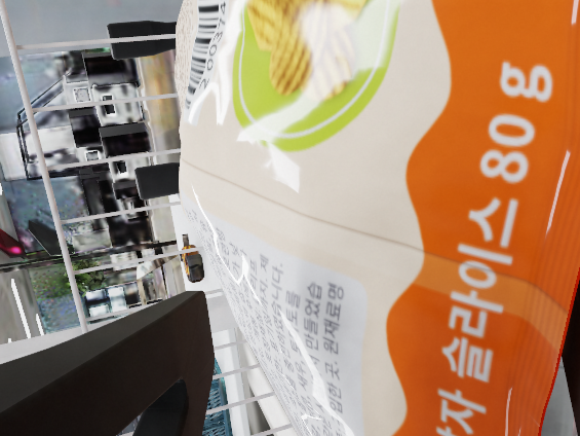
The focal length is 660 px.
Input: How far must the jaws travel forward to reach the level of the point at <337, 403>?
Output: about 0.011 m
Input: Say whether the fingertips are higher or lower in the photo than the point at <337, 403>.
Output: higher
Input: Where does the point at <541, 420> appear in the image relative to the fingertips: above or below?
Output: below
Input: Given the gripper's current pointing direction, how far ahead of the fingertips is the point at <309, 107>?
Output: about 0.024 m
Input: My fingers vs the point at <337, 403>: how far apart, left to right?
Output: left: 0.009 m
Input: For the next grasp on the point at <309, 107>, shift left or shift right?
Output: left
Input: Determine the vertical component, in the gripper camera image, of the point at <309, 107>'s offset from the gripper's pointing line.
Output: up: 0.027 m
